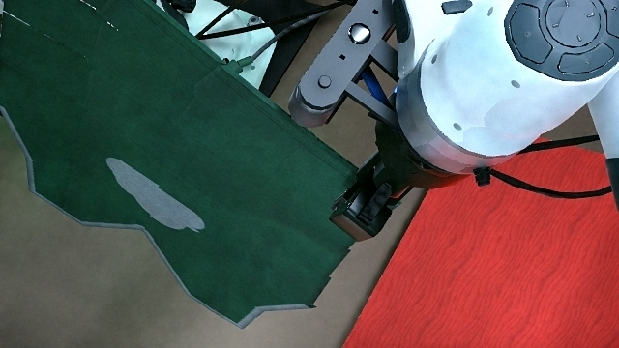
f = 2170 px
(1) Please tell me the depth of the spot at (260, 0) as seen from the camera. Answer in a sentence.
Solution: The depth is 230 cm.
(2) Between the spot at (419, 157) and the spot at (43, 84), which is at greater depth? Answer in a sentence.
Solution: The spot at (43, 84) is more distant.
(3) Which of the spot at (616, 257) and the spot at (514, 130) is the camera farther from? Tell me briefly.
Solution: Farther: the spot at (616, 257)
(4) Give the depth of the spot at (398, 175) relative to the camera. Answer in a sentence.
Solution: It's about 141 cm away.
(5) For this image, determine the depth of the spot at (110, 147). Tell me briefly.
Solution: 176 cm or so.
